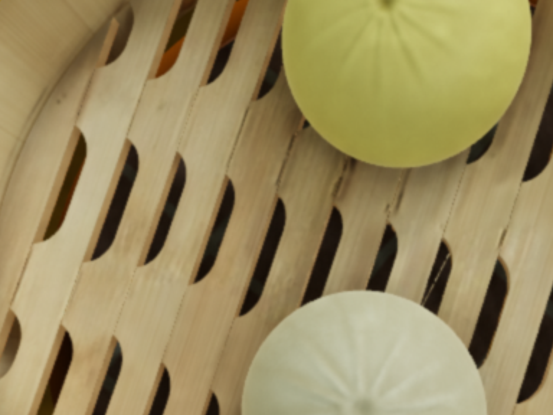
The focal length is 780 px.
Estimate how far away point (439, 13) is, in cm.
15.4
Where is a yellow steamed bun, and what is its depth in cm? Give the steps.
Location: (401, 13)
Edges: (282, 34), (531, 34)
Size in pixels = 531 − 282 = 249 px
True size ≈ 5.3 cm
Distance from the camera = focal length × true size ÷ size in pixels = 780 × 5.3 ÷ 249 = 16.6 cm
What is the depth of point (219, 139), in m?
0.196
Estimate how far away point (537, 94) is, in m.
0.189
